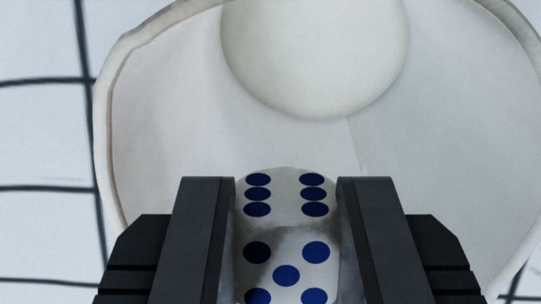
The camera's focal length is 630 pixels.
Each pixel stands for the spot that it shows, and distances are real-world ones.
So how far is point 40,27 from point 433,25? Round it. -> 10 centimeters
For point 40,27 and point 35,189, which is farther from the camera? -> point 35,189
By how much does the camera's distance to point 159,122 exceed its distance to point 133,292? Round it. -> 5 centimeters
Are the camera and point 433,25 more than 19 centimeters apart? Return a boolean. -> false
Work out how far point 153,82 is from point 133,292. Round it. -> 5 centimeters
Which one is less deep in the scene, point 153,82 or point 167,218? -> point 167,218
